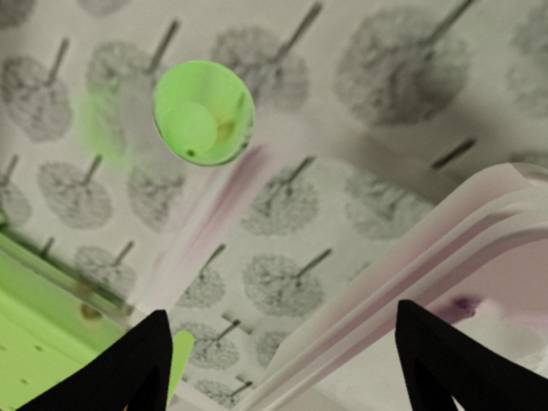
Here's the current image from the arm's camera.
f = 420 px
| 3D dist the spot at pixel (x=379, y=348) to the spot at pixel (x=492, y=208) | 15 centimetres |
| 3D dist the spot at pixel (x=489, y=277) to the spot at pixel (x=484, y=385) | 16 centimetres |
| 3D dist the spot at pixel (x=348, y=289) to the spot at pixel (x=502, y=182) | 9 centimetres |
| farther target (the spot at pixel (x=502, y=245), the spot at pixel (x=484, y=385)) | the spot at pixel (x=502, y=245) |
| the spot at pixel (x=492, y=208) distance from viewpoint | 13 centimetres |
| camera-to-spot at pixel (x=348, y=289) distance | 22 centimetres |
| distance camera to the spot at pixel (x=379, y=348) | 26 centimetres |
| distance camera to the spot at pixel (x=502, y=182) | 16 centimetres |
